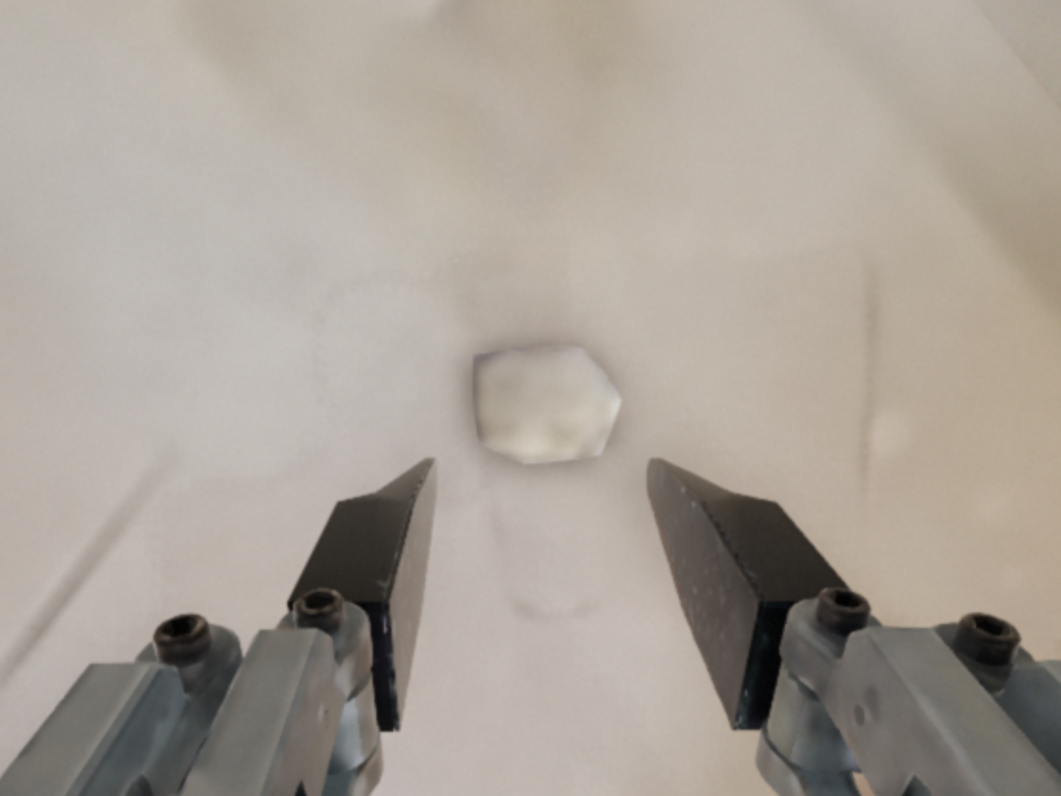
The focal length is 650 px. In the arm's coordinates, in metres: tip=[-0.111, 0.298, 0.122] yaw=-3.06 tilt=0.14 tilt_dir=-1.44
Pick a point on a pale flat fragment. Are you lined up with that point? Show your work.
Pale flat fragment: at (521, 386)
Where the gripper would land: (535, 437)
Error right in the picture ~ -0.004 m
Error up in the picture ~ 0.012 m
Picture right, in the arm's axes = (cos(yaw), sin(yaw)) = (cos(-3.06), sin(-3.06)) = (-0.997, -0.082)
Picture up, in the arm's axes = (-sin(yaw), cos(yaw)) = (0.082, -0.997)
Move = error right * picture right + error up * picture up = -0.004 * (-0.997, -0.082) + 0.012 * (0.082, -0.997) = (0.005, -0.012) m
Goal = tip + move = (-0.111, 0.298) + (0.005, -0.012) = (-0.106, 0.286) m
Length of the move = sqrt(0.005**2 + (-0.012)**2) = 0.013 m
Lined up (within 0.02 m)? 0.013 < 0.02, so yes
